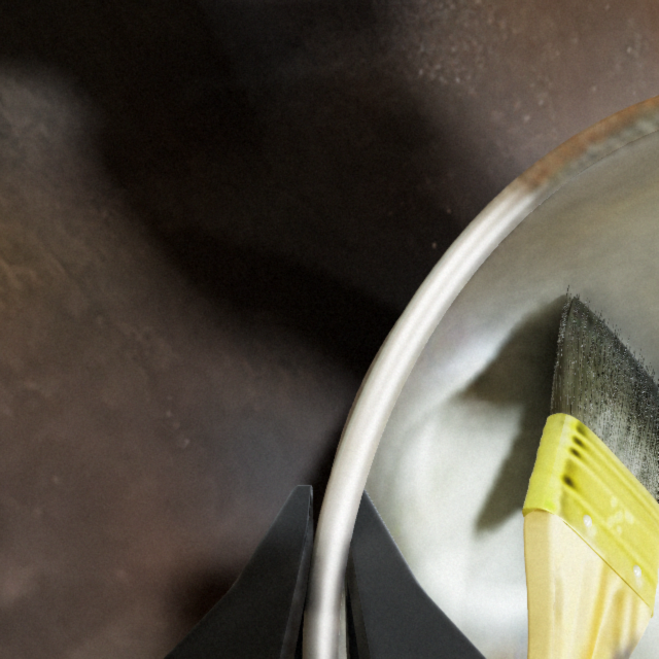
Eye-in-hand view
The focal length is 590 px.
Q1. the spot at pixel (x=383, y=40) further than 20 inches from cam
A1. Nope

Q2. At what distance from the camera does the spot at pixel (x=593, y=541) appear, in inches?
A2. I'd estimate 5.2 inches.

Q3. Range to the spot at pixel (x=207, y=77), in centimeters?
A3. About 18.1 centimeters from the camera.

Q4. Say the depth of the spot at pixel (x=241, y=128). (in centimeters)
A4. 18.4 centimeters.

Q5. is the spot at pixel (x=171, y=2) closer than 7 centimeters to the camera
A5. Nope

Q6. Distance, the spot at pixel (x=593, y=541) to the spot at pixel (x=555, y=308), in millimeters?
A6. Around 65 millimeters.

